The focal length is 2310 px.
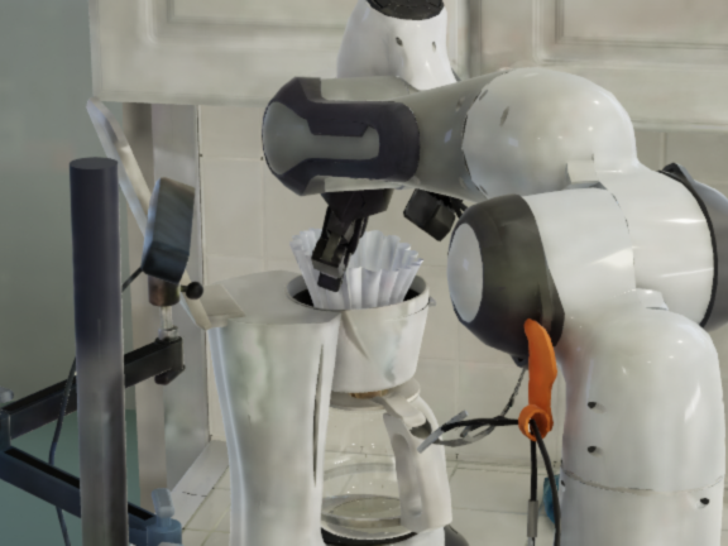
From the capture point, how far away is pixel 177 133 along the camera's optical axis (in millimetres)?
2593

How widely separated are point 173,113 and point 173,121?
1.0 cm

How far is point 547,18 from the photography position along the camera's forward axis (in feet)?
7.070

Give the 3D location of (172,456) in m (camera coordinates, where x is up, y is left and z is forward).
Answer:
(-0.217, 0.226, 2.718)

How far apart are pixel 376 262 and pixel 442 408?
1.167 feet

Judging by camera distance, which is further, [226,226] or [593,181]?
[226,226]

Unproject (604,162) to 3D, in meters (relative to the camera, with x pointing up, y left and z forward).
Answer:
(0.078, -0.169, 1.623)

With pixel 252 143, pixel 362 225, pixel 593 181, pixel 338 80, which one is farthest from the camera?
pixel 252 143

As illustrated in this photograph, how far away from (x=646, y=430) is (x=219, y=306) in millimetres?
794

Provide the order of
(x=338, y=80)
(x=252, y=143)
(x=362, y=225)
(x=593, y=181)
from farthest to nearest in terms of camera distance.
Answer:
(x=252, y=143) > (x=362, y=225) > (x=338, y=80) > (x=593, y=181)

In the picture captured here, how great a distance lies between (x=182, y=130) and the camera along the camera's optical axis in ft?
8.499

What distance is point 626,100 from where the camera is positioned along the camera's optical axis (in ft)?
7.079

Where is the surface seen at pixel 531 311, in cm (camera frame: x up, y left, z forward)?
(-2.6, -11.2, 154.2)

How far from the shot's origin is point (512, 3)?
2.154m

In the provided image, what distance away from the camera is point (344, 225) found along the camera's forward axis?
6.940 feet

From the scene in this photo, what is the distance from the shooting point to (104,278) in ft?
4.927

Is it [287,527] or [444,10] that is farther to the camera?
[287,527]

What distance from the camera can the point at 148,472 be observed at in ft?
9.022

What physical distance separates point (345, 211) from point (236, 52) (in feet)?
0.758

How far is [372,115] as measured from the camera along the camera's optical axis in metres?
1.781

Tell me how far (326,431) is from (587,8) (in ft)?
1.597

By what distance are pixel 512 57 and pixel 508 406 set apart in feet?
1.377

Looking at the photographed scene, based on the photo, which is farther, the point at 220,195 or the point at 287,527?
the point at 220,195
